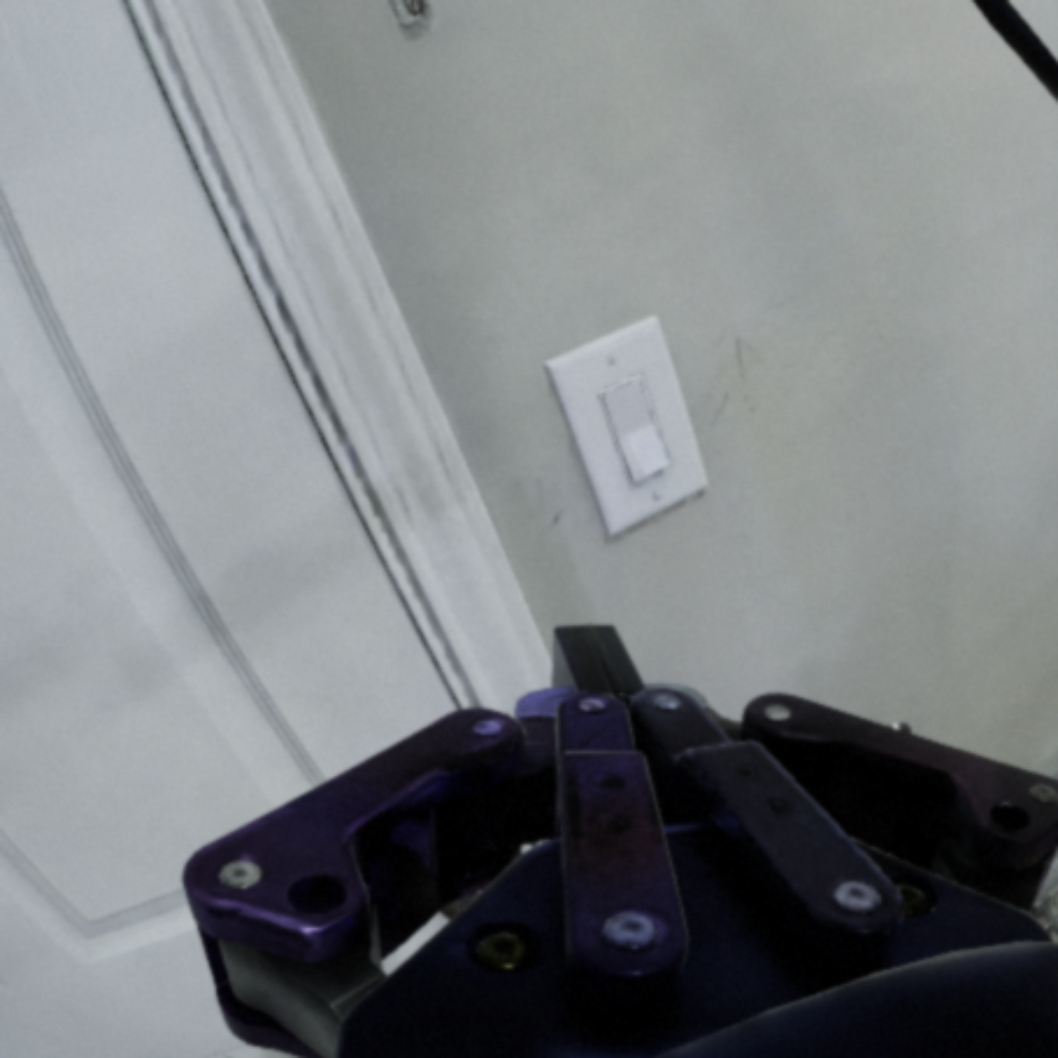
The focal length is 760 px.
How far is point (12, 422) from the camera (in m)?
0.387
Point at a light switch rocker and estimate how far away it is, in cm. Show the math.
Pixel: (645, 461)
Edge pixels: (619, 386), (650, 474)
Span in the image = √((650 - 619)² + (474 - 386)²) = 93 px
Real span ≈ 6.0 cm
Depth = focal length · real span / span in the image = 760 · 6.0 / 93 = 49.0 cm
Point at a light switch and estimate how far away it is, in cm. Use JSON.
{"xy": [631, 349], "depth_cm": 44.8}
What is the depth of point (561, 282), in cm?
43.2
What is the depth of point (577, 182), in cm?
41.3
